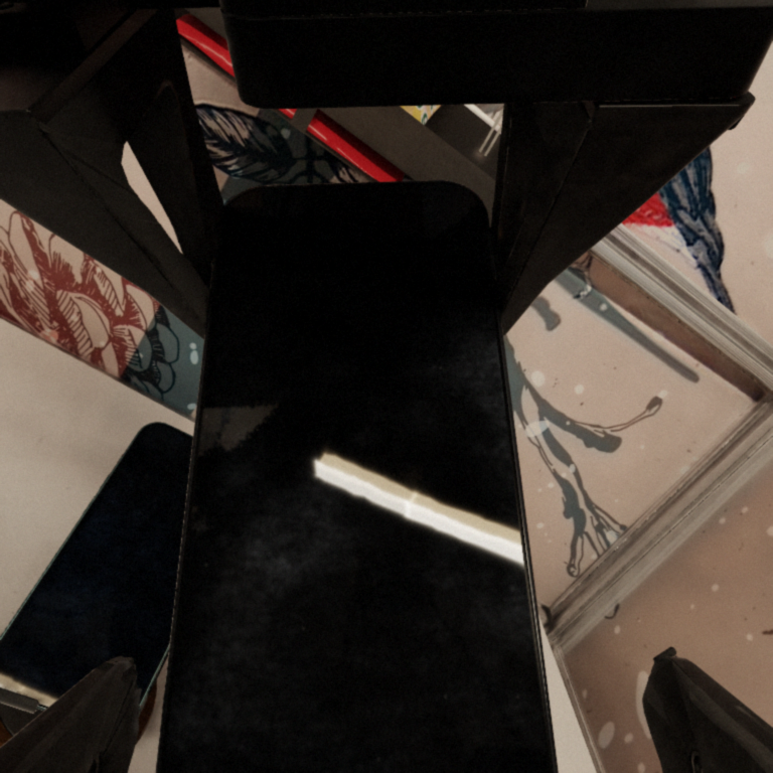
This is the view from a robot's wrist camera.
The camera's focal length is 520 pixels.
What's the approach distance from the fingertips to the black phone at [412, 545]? Approx. 20 mm.
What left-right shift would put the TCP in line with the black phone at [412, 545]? 4 mm to the right or so.
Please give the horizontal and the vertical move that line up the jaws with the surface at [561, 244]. Slide 32 mm to the right and 71 mm up.
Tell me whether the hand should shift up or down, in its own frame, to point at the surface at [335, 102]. For pointing at the surface at [335, 102], the required vertical shift in the gripper's own frame is up.
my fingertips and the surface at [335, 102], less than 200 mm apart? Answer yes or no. yes
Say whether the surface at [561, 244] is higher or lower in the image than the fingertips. In the image, the surface at [561, 244] appears higher than the fingertips.
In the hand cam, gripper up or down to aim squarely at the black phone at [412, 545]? Up.
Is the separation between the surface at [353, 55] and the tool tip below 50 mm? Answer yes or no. no
